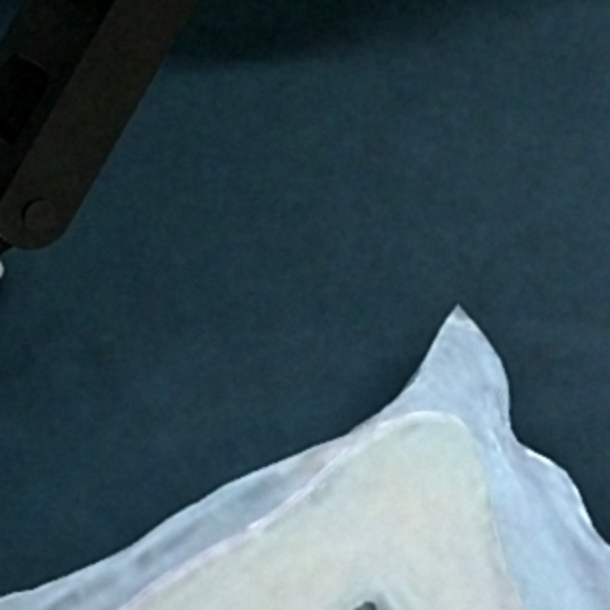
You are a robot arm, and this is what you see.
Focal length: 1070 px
In terms of distance to the camera, which is greater: point (541, 20) or point (591, 326)?
point (541, 20)
the depth at point (153, 157)?
33 centimeters
Along the viewing direction, how far away is point (597, 342)?
30 centimeters
Point (372, 104) — depth?
34 centimeters
How far away does point (507, 64) sit from the point where this was shot?
34 centimeters
I want to know how far point (257, 263) is from the camera.
31 centimeters
Using depth, how far is point (507, 64) from point (257, 263)?
11 centimeters
